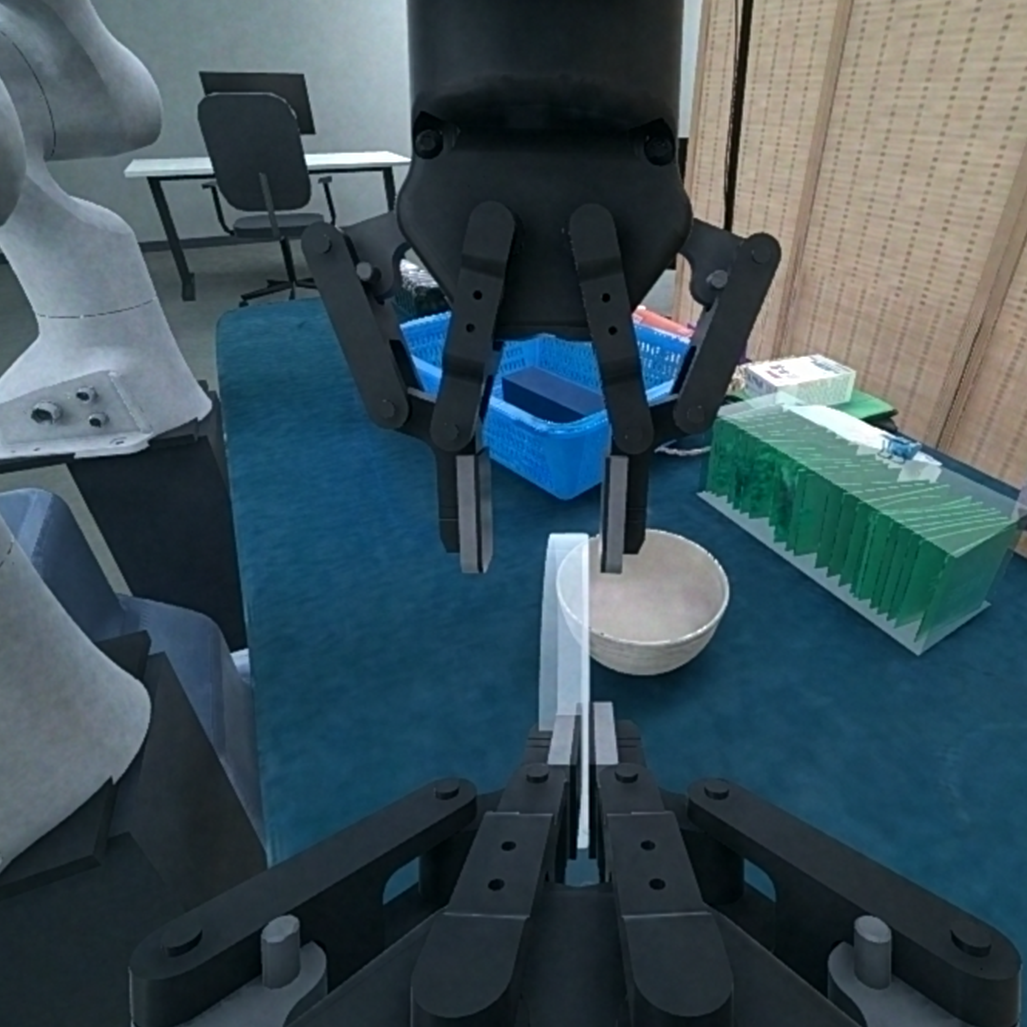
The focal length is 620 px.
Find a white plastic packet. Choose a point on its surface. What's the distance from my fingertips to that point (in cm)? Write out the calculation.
Where the fingertips would meet: pixel (584, 748), depth ~ 17.0 cm
White plastic packet: pixel (828, 420), depth ~ 54.5 cm
Forward = object depth - fingertip depth = 54.5 - 17.0 = 37.5 cm
Right of the fingertips ~ 20.8 cm
Down from the fingertips ~ -12.2 cm
Total distance = sqrt(forward**2 + right**2 + down**2) = sqrt(37.5**2 + 20.8**2 + (-12.2)**2) = 44.6 cm
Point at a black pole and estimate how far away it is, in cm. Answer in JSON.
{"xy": [729, 170], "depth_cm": 114.4}
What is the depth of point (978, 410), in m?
1.220
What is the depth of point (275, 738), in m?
0.387
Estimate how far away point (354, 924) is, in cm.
10.3
